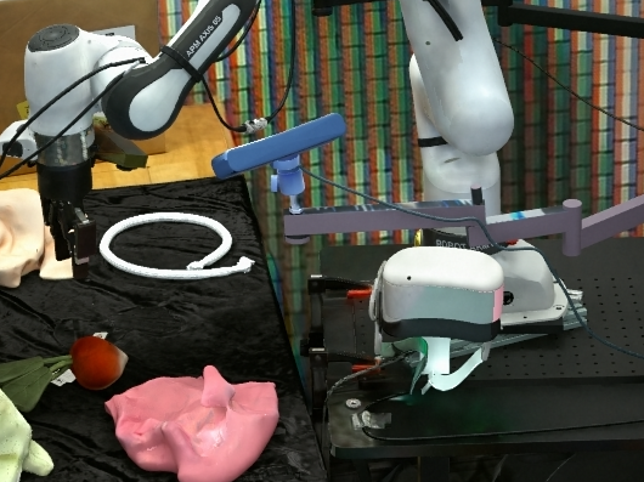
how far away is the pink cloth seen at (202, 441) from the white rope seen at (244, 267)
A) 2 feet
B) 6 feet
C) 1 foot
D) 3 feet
A)
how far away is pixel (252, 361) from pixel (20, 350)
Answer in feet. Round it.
1 foot
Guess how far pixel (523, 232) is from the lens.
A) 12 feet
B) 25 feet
A)
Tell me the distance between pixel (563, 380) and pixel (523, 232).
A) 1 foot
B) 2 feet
B)
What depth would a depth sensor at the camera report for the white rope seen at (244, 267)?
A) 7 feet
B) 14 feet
B)
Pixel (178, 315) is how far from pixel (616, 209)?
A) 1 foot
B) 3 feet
B)
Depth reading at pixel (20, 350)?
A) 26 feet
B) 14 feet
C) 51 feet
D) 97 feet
B)
